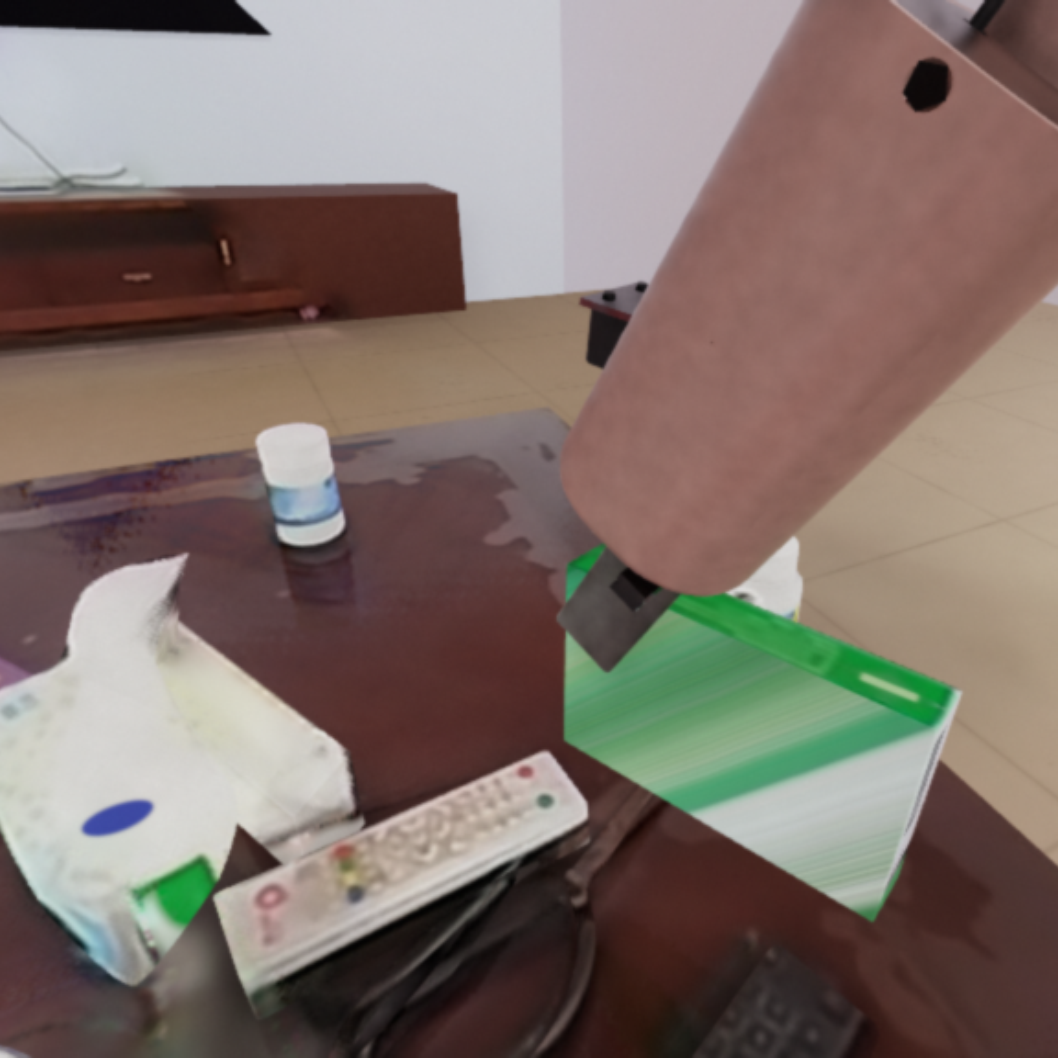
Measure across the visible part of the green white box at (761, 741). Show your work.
True span ≈ 12.4 cm
Opposite edges: (565, 661), (921, 807)
Span in the image = √((921 - 565)² + (807 - 661)²) = 385 px
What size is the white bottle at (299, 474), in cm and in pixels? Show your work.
True span ≈ 8.6 cm
Opposite edges: (289, 424), (314, 548)
Span in the image = √((314 - 289)² + (548 - 424)²) = 126 px
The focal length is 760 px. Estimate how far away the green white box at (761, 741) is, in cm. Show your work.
Depth = focal length × true span / span in the image = 760 × 12.4 / 385 = 24.5 cm
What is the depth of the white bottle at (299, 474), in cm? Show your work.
Depth = focal length × true span / span in the image = 760 × 8.6 / 126 = 51.9 cm
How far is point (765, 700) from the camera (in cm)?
22.5
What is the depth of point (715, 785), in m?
0.252
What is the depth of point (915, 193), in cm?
9.1
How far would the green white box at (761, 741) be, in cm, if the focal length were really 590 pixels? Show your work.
Depth = focal length × true span / span in the image = 590 × 12.4 / 385 = 19.0 cm
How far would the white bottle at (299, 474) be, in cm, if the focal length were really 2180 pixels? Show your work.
Depth = focal length × true span / span in the image = 2180 × 8.6 / 126 = 148.8 cm
